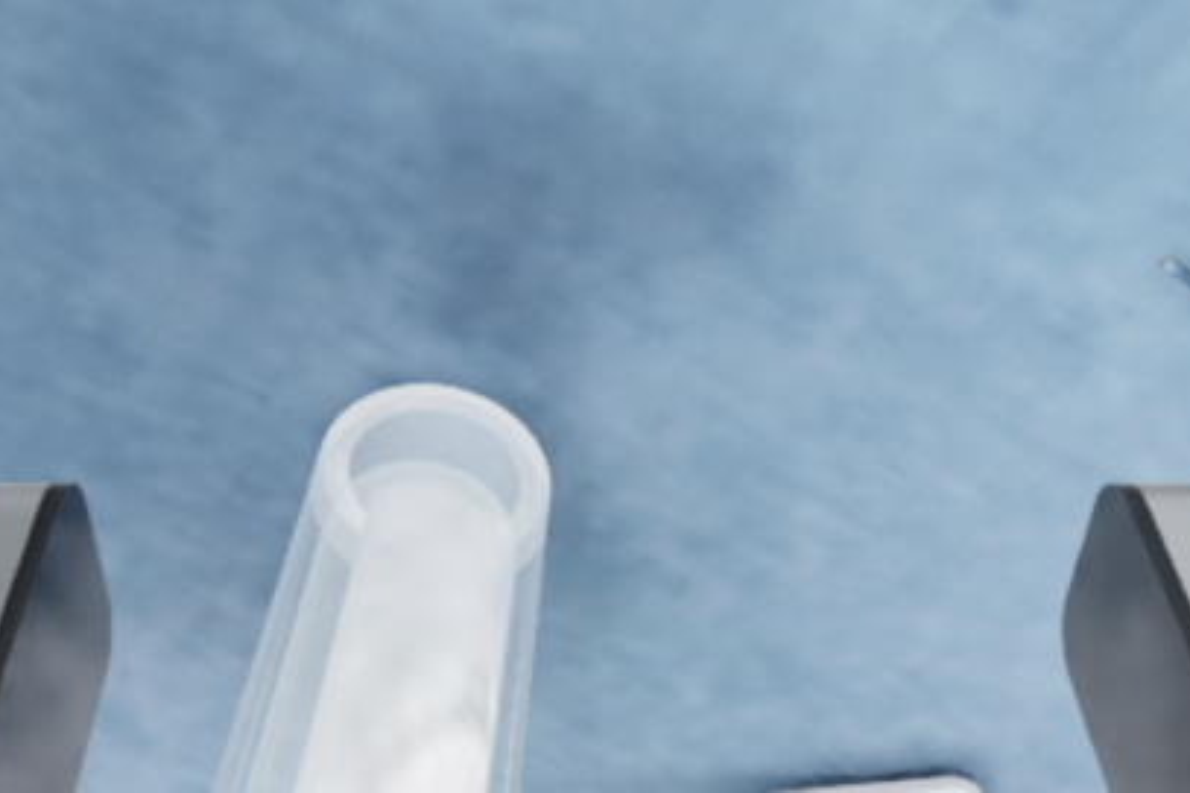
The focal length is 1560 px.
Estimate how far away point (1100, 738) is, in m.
0.13
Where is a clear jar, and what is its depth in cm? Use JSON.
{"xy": [402, 624], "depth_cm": 32.5}
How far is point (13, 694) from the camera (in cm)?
11.3
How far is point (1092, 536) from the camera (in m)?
0.13
